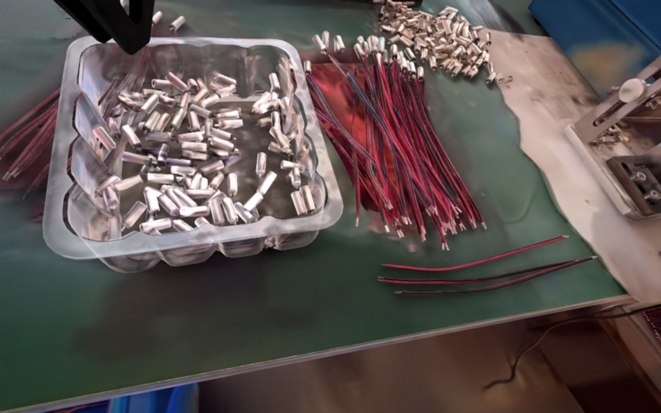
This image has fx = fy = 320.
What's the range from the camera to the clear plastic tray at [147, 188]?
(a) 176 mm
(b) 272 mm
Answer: (a) 176 mm
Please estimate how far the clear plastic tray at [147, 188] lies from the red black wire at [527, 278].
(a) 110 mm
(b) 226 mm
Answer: (b) 226 mm
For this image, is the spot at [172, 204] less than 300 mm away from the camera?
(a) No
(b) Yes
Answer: (b) Yes
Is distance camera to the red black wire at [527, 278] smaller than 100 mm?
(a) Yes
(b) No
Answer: (b) No
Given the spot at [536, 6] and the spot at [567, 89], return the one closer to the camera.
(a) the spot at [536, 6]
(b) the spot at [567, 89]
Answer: (b) the spot at [567, 89]
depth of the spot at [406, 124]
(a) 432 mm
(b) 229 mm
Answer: (b) 229 mm
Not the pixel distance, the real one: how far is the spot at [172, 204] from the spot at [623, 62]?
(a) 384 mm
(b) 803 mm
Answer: (a) 384 mm
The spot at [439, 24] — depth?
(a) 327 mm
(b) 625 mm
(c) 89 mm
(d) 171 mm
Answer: (a) 327 mm
